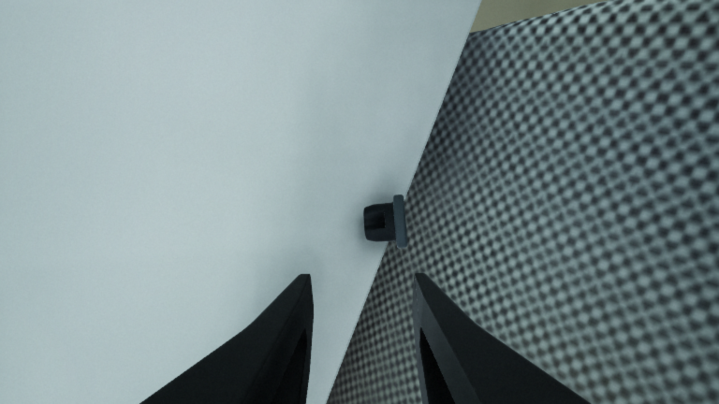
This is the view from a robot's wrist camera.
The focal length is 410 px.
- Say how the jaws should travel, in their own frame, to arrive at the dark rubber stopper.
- 0.005 meters to the right / 0.004 meters up / 0.032 meters forward.
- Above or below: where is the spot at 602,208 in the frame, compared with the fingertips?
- Above.
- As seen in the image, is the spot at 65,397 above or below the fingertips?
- Below.
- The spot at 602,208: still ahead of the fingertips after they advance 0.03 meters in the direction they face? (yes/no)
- No.
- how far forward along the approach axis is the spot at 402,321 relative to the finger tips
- 0.043 meters.
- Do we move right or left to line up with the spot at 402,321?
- Right.
